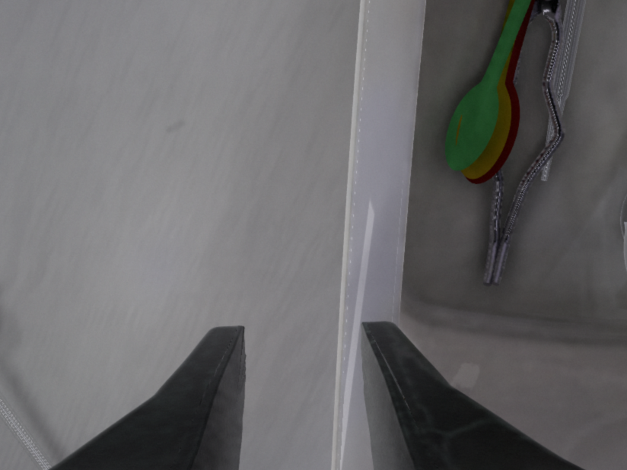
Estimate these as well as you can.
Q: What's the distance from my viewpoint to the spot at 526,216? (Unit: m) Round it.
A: 0.37
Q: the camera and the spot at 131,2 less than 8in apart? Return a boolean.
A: False
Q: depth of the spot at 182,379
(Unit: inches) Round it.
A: 5
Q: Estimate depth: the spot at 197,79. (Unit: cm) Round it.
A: 36
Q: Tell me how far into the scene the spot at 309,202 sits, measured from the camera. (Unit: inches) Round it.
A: 15
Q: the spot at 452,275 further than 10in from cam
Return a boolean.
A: True
